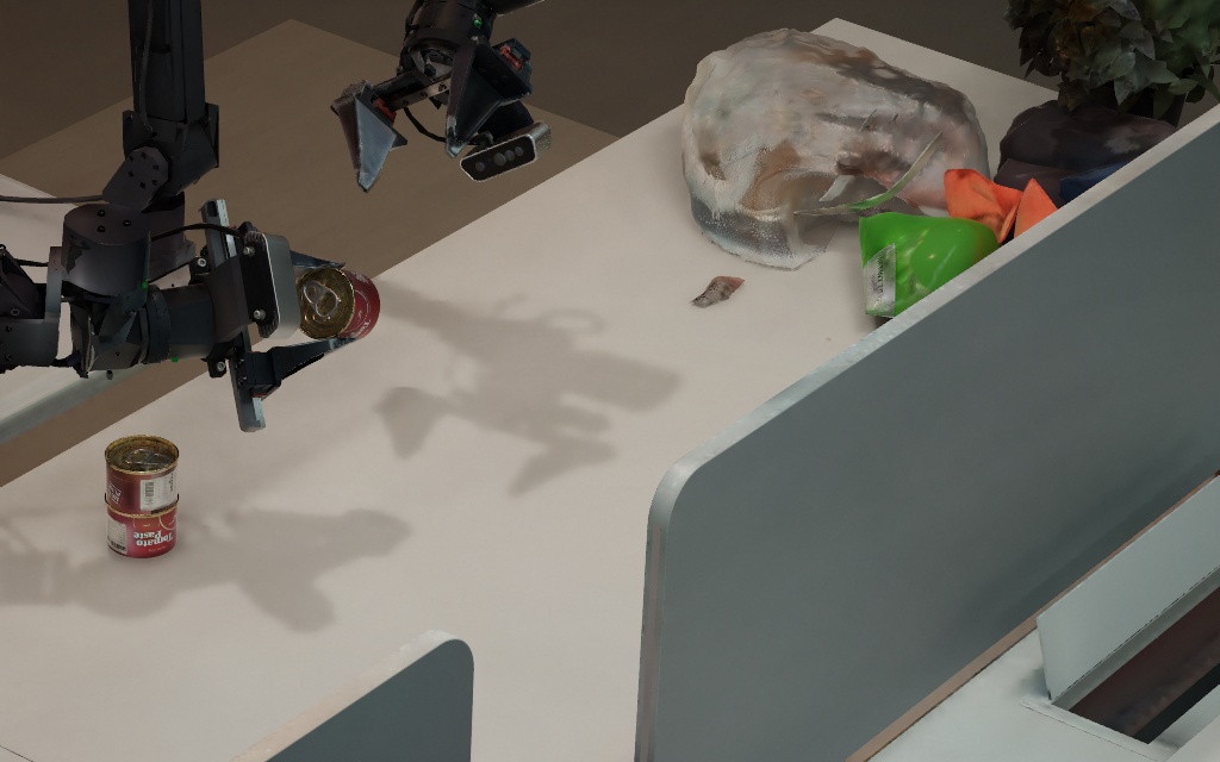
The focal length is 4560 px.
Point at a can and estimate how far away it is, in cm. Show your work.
Position in the image: (147, 473)
Opposite edges: (106, 474), (177, 474)
Span in the image = 177 - 106 = 71 px
True span ≈ 5.2 cm
Depth = focal length · true span / span in the image = 4560 · 5.2 / 71 = 334.0 cm
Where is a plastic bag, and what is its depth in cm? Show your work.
Position in the image: (840, 154)
Opposite edges: (685, 181), (957, 90)
Span in the image = √((957 - 685)² + (181 - 90)²) = 287 px
True span ≈ 24.2 cm
Depth = focal length · true span / span in the image = 4560 · 24.2 / 287 = 384.5 cm
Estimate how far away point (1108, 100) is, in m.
3.962
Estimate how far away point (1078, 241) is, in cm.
316.3
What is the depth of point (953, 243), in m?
3.700
